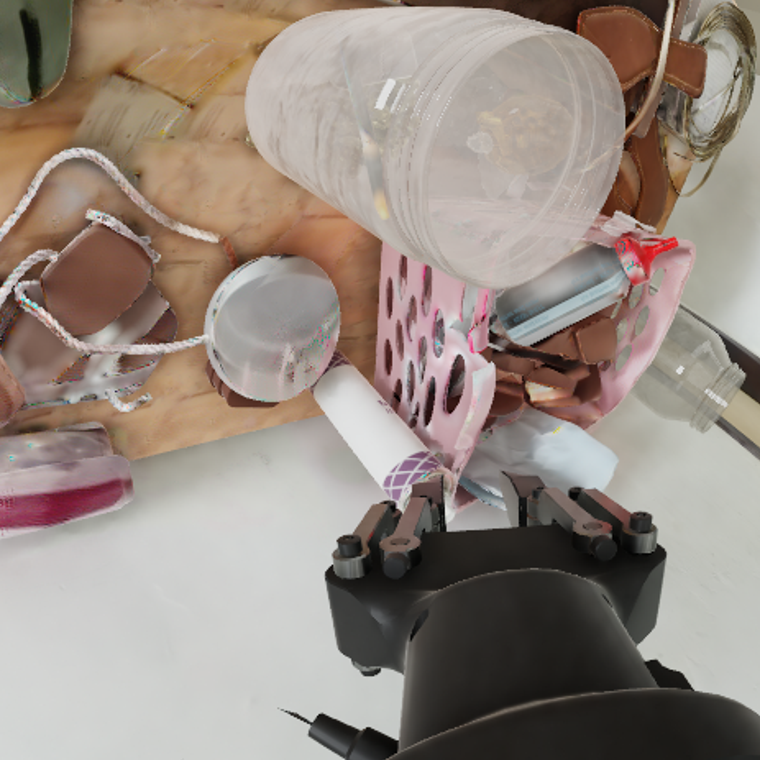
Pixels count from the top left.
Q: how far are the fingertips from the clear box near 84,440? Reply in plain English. approx 281 millimeters
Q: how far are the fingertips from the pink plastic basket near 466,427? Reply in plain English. approx 90 millimeters
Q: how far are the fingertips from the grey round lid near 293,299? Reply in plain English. approx 195 millimeters
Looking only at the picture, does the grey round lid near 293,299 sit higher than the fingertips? yes
